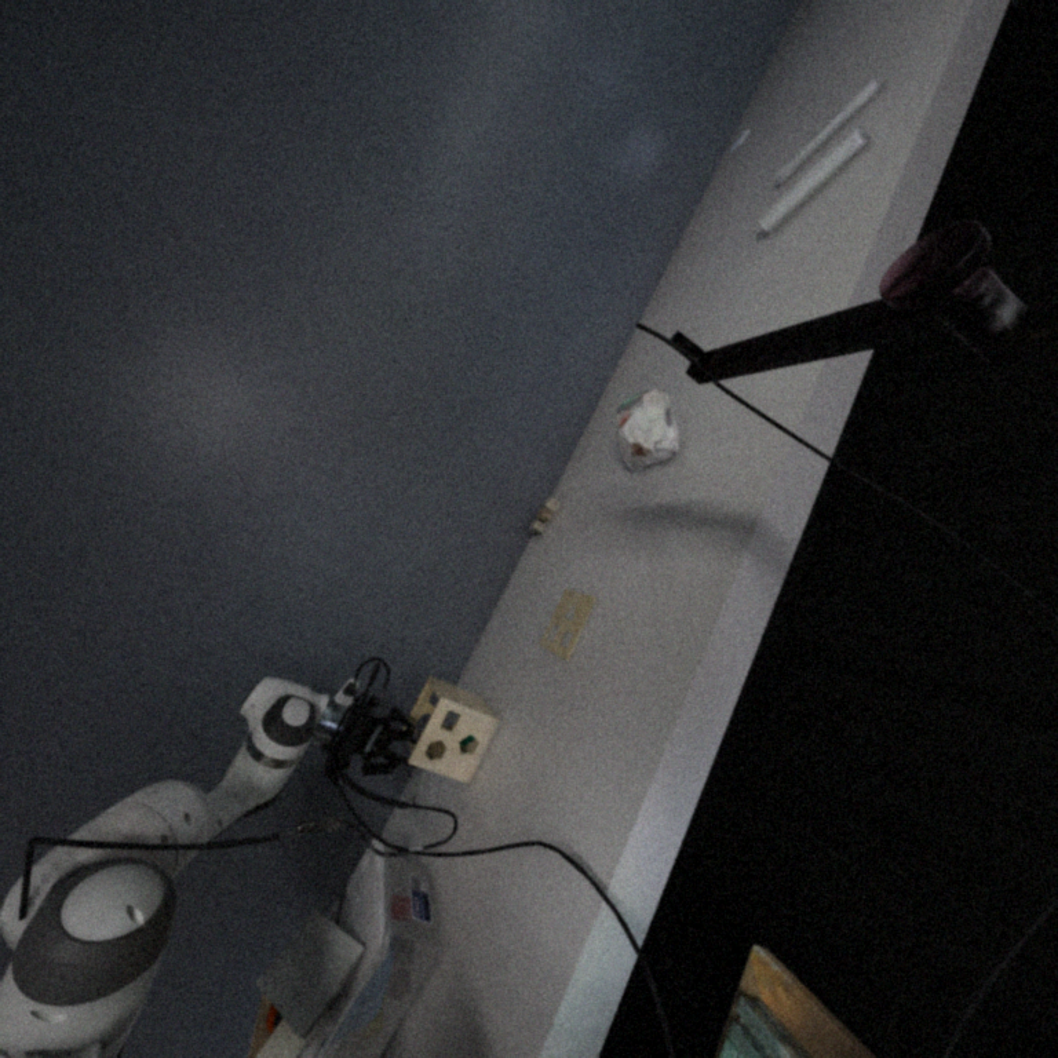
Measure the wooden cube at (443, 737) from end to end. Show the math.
Actual size ~ 18.6 cm
Edge pixels: (428, 769), (467, 691)
Size in the image = sqrt((467 - 428)**2 + (769 - 691)**2) = 87 px
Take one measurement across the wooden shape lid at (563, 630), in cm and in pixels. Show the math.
Actual size ~ 13.1 cm
Edge pixels: (553, 652), (581, 593)
Size in the image = sqrt((581 - 553)**2 + (652 - 593)**2) = 65 px
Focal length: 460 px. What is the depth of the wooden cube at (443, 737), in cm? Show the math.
Distance from the camera = focal length * actual size / size in the image = 460 * 18.6 / 87 = 98.3 cm
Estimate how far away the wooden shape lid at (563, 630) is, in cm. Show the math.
Distance from the camera = focal length * actual size / size in the image = 460 * 13.1 / 65 = 92.7 cm
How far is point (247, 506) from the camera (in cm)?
106.3
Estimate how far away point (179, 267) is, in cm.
100.7
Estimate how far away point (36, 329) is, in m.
0.918
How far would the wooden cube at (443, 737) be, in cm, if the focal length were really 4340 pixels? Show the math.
Distance from the camera = focal length * actual size / size in the image = 4340 * 18.6 / 87 = 927.9 cm
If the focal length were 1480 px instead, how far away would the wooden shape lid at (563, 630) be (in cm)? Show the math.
Distance from the camera = focal length * actual size / size in the image = 1480 * 13.1 / 65 = 298.3 cm
